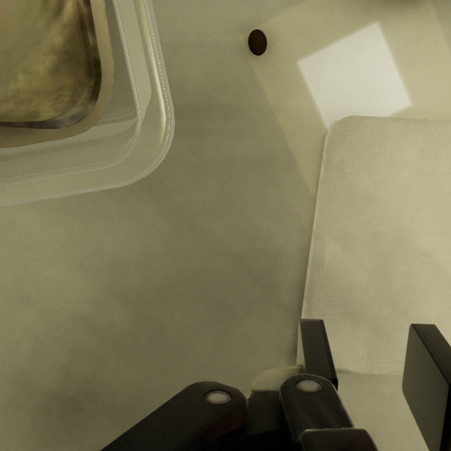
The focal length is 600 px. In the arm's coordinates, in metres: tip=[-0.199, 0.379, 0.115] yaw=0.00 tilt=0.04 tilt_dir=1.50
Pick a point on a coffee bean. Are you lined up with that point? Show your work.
Coffee bean: at (257, 45)
Where the gripper would land: (320, 251)
Gap right in the picture ≈ -0.034 m
Gap up in the picture ≈ 0.092 m
Picture right, in the arm's axes = (cos(yaw), sin(yaw)) = (cos(0.00), sin(0.00)) = (1.000, 0.000)
Picture up, in the arm's axes = (-sin(yaw), cos(yaw)) = (0.000, 1.000)
Move = gap right × picture right + gap up × picture up = -0.034 × (1.000, 0.000) + 0.092 × (0.000, 1.000) = (-0.034, 0.092) m
Target = tip + move = (-0.199, 0.379) + (-0.034, 0.092) = (-0.233, 0.471) m
Length of the move = √((-0.034)² + 0.092²) = 0.098 m
Lined up (within 0.02 m)? 0.098 ≥ 0.02, so no
